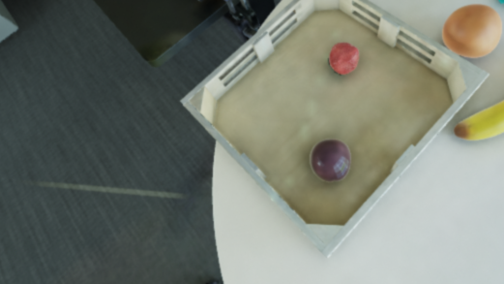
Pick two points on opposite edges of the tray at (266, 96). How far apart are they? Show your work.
True size ≈ 29.9 cm
Opposite edges: (253, 180), (397, 18)
Size in the image = √((397 − 253)² + (180 − 18)²) = 217 px
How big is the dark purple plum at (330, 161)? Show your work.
True size ≈ 5.3 cm
Opposite edges: (330, 138), (330, 181)
Size in the image = 181 − 138 = 43 px
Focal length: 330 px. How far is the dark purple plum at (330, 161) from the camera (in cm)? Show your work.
Depth = focal length × true size ÷ size in the image = 330 × 5.3 ÷ 43 = 40.7 cm
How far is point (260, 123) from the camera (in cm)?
49.0
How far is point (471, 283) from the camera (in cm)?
37.5
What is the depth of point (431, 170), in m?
0.43
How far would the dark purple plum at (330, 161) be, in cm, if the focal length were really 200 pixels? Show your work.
Depth = focal length × true size ÷ size in the image = 200 × 5.3 ÷ 43 = 24.7 cm
